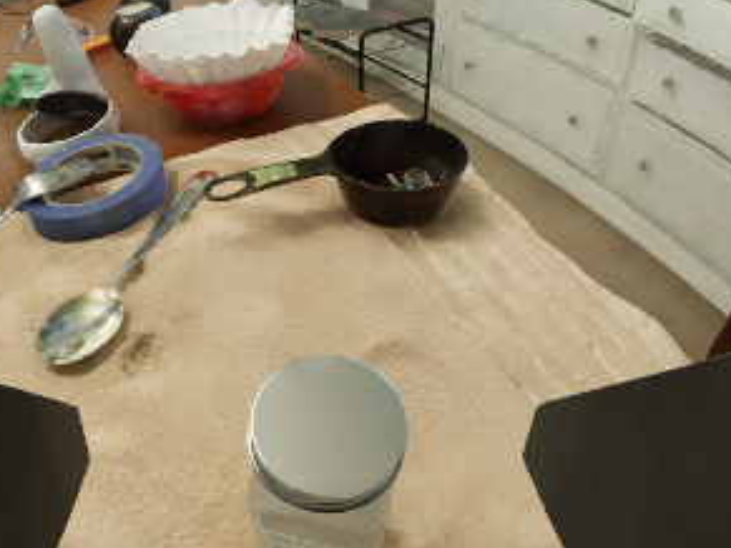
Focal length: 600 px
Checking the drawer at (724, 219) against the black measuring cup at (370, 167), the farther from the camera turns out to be the drawer.
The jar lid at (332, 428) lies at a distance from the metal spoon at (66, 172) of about 32.5 centimeters.
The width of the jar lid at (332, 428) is 4.2 centimeters.
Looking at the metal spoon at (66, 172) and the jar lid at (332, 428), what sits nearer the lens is the jar lid.
